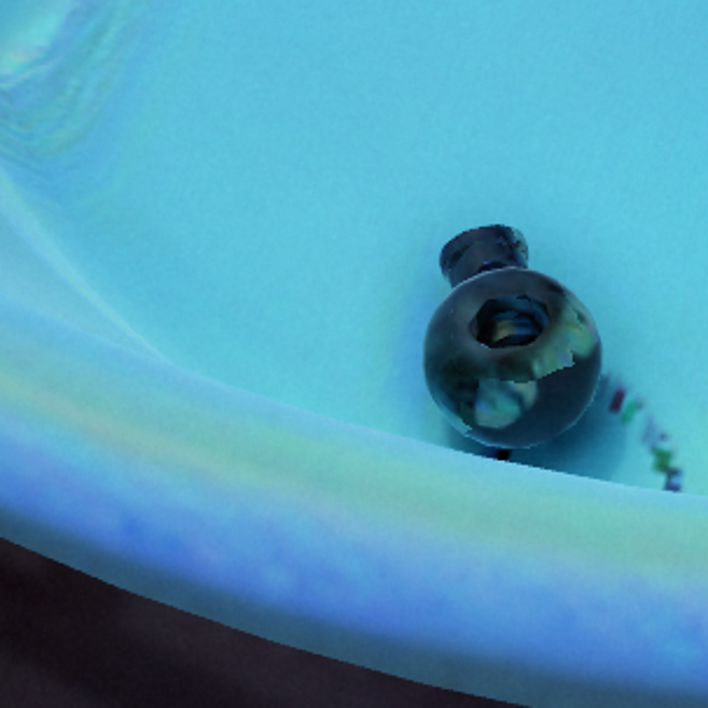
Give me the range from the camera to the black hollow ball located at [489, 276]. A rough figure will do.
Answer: 25 centimetres
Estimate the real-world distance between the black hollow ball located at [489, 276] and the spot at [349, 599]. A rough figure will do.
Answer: 10 centimetres
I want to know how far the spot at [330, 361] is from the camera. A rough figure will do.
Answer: 27 centimetres
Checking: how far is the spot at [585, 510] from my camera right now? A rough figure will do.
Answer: 15 centimetres
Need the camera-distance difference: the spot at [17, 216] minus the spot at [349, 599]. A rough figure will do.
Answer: 11 centimetres
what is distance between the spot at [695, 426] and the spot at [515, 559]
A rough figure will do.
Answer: 11 centimetres
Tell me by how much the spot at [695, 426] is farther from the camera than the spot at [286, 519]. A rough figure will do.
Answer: 11 centimetres
